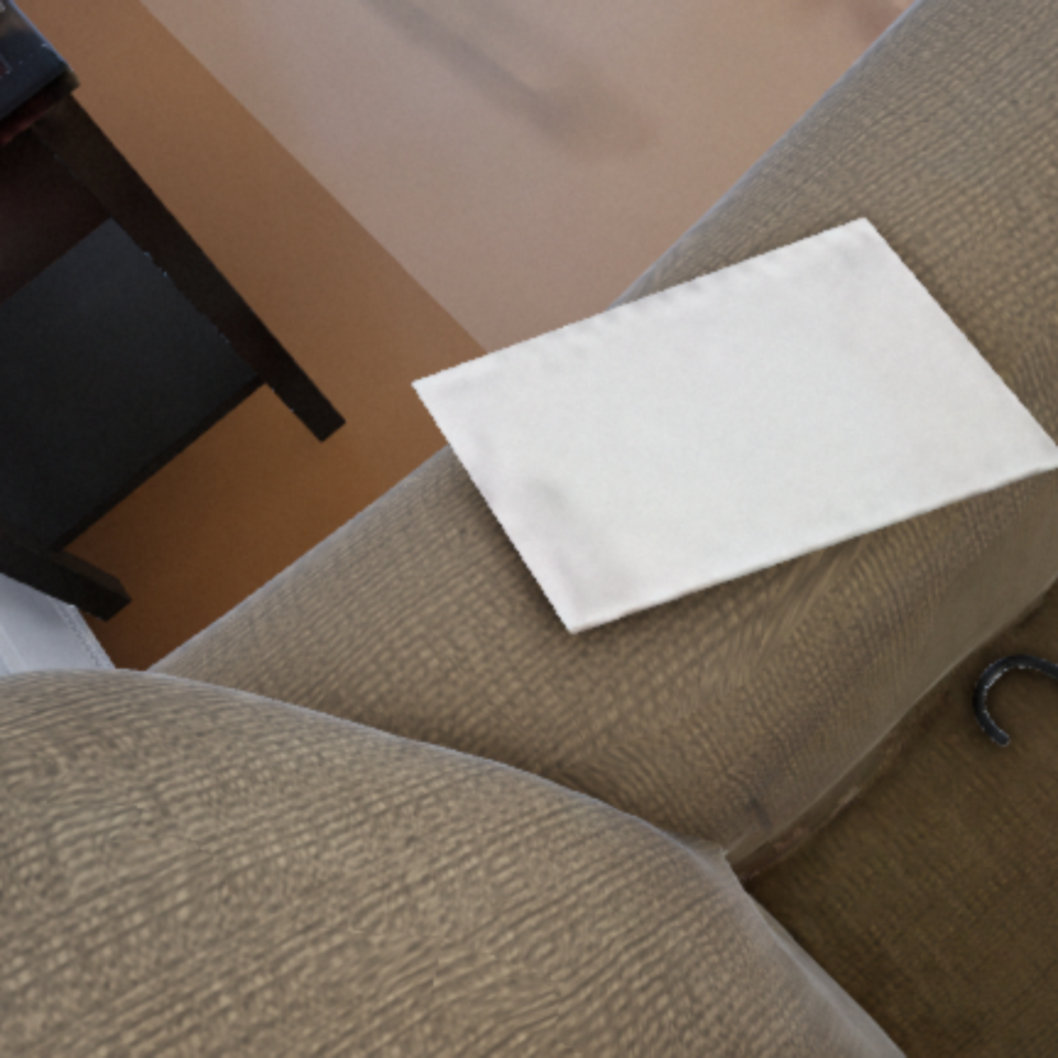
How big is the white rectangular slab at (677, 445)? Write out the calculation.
Actual size ≈ 19.7 cm
Endpoints: (495, 512), (967, 339)
Size in pixels = √((967 - 495)² + (512 - 339)²) = 503 px
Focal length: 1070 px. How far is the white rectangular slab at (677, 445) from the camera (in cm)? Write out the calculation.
Distance from the camera = focal length × actual size / size in pixels = 1070 × 19.7 / 503 = 41.9 cm
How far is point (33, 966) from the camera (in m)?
0.262
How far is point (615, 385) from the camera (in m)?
0.440
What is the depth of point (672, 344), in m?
0.441
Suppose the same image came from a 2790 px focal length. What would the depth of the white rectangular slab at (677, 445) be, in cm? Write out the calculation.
Distance from the camera = focal length × actual size / size in pixels = 2790 × 19.7 / 503 = 109.3 cm
